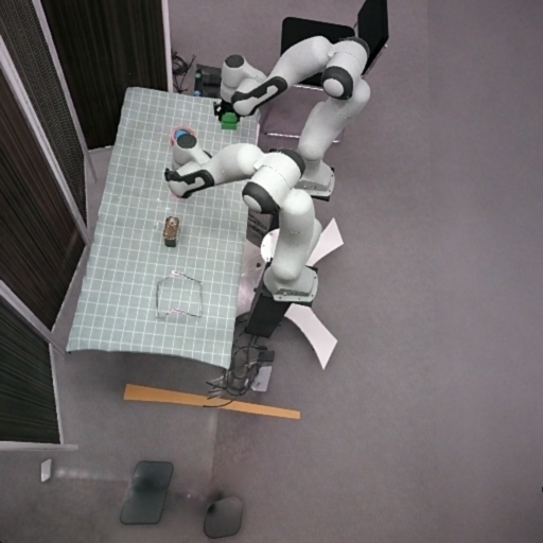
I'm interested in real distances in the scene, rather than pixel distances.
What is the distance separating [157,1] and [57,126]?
0.623m

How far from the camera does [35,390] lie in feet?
6.022

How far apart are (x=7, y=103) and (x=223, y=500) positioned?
190.5 cm

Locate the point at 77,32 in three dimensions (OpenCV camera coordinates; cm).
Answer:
(-74.6, -92.2, 186.4)

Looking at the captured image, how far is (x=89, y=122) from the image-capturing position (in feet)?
7.711

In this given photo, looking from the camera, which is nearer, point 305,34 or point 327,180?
point 327,180

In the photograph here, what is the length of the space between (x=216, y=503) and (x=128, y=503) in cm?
40.7

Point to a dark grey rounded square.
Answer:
(217, 526)

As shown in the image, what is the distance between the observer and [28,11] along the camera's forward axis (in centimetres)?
159.2

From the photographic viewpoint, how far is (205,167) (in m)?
1.497

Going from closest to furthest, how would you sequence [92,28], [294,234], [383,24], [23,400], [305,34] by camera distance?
[294,234] → [23,400] → [92,28] → [383,24] → [305,34]

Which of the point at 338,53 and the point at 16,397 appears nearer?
the point at 338,53

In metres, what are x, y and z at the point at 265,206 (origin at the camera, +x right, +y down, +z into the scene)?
(-0.016, -0.183, 1.354)

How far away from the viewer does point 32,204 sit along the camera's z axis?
167.0 centimetres

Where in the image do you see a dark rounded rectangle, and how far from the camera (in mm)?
(141, 512), 2233 mm

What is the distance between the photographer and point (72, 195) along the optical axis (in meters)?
2.090

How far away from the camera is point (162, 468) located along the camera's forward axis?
231.0 centimetres

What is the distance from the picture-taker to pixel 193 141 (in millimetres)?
1634

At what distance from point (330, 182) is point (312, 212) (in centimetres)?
74.5
